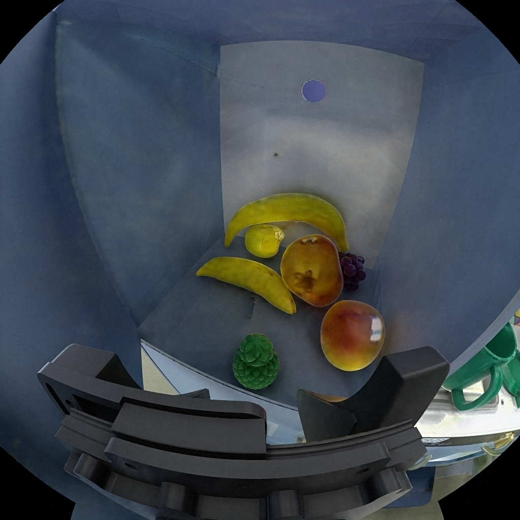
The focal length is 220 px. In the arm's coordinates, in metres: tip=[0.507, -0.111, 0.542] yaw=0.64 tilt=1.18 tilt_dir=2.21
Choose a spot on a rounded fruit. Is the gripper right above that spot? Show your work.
Rounded fruit: at (316, 280)
Spot straight below the gripper: (252, 444)
Offset right in the picture ≈ 0.065 m
Offset up in the picture ≈ 0.114 m
Picture right, in the arm's axes = (cos(yaw), sin(yaw)) = (cos(0.64), sin(0.64)) = (0.802, 0.597)
Picture up, in the arm's axes = (-sin(yaw), cos(yaw)) = (-0.597, 0.802)
Move = offset right · picture right + offset up · picture up = 0.065 · (0.802, 0.597) + 0.114 · (-0.597, 0.802) = (-0.016, 0.130) m
New position = tip + move = (0.507, -0.111) + (-0.016, 0.130) = (0.491, 0.019) m
Length of the move = √((-0.016)² + 0.130²) = 0.131 m
Lined up (within 0.02 m)? 0.131 ≥ 0.02, so no
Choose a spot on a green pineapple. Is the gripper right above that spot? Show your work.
Green pineapple: at (254, 350)
Spot straight below the gripper: (252, 444)
Offset right in the picture ≈ 0.001 m
Offset up in the picture ≈ 0.030 m
Picture right, in the arm's axes = (cos(yaw), sin(yaw)) = (cos(0.64), sin(0.64)) = (0.802, 0.597)
Picture up, in the arm's axes = (-sin(yaw), cos(yaw)) = (-0.597, 0.802)
Move = offset right · picture right + offset up · picture up = 0.001 · (0.802, 0.597) + 0.030 · (-0.597, 0.802) = (-0.017, 0.025) m
New position = tip + move = (0.507, -0.111) + (-0.017, 0.025) = (0.490, -0.086) m
Length of the move = √((-0.017)² + 0.025²) = 0.030 m
Lined up (within 0.02 m)? 0.030 ≥ 0.02, so no
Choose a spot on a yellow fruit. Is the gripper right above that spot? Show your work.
Yellow fruit: at (276, 296)
Spot straight below the gripper: (252, 444)
Offset right in the picture ≈ 0.025 m
Offset up in the picture ≈ 0.116 m
Picture right, in the arm's axes = (cos(yaw), sin(yaw)) = (cos(0.64), sin(0.64)) = (0.802, 0.597)
Picture up, in the arm's axes = (-sin(yaw), cos(yaw)) = (-0.597, 0.802)
Move = offset right · picture right + offset up · picture up = 0.025 · (0.802, 0.597) + 0.116 · (-0.597, 0.802) = (-0.049, 0.108) m
New position = tip + move = (0.507, -0.111) + (-0.049, 0.108) = (0.458, -0.003) m
Length of the move = √((-0.049)² + 0.108²) = 0.119 m
Lined up (within 0.02 m)? 0.119 ≥ 0.02, so no
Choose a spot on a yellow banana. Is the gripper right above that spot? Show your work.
Yellow banana: at (321, 219)
Spot straight below the gripper: (252, 444)
Offset right in the picture ≈ 0.085 m
Offset up in the picture ≈ 0.197 m
Picture right, in the arm's axes = (cos(yaw), sin(yaw)) = (cos(0.64), sin(0.64)) = (0.802, 0.597)
Picture up, in the arm's axes = (-sin(yaw), cos(yaw)) = (-0.597, 0.802)
Move = offset right · picture right + offset up · picture up = 0.085 · (0.802, 0.597) + 0.197 · (-0.597, 0.802) = (-0.049, 0.209) m
New position = tip + move = (0.507, -0.111) + (-0.049, 0.209) = (0.458, 0.098) m
Length of the move = √((-0.049)² + 0.209²) = 0.215 m
Lined up (within 0.02 m)? 0.215 ≥ 0.02, so no
